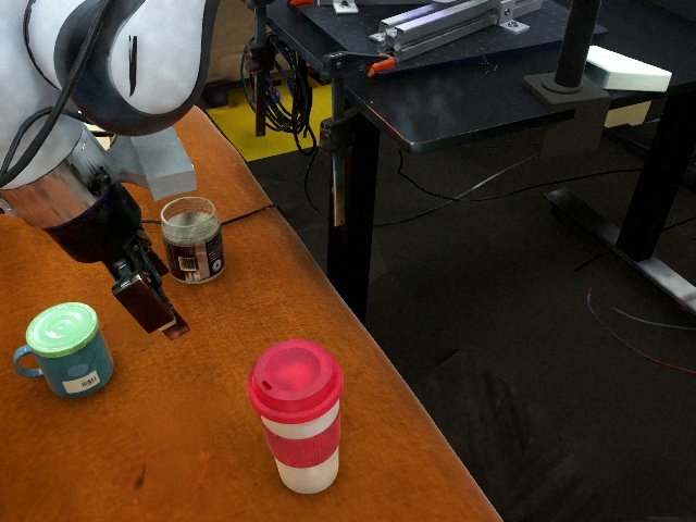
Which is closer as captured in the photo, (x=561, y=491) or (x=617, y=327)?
(x=561, y=491)

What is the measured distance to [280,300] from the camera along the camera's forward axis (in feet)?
3.478

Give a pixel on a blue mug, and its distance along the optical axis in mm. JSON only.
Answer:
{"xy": [96, 371], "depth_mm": 898}

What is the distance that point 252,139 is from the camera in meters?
2.300

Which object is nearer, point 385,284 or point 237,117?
point 385,284

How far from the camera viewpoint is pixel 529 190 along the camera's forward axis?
2.129 metres

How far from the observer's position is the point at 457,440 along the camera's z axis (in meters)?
1.413

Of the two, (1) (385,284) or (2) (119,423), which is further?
(1) (385,284)

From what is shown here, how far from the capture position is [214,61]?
2339 mm

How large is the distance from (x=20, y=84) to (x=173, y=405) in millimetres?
502

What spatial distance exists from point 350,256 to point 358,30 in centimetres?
40.1

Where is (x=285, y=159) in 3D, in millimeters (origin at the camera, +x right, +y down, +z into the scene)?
(-193, -314, 2215)

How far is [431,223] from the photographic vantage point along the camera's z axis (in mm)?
1981

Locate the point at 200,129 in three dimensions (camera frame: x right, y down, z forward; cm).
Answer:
(-30.5, -27.1, 148.6)

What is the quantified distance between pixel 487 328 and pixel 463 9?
2.784 ft

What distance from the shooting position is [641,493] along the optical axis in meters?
1.337

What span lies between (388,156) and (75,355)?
1.530 meters

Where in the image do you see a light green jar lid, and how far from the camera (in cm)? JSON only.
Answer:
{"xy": [59, 325], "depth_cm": 87.9}

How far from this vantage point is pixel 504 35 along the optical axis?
1.054m
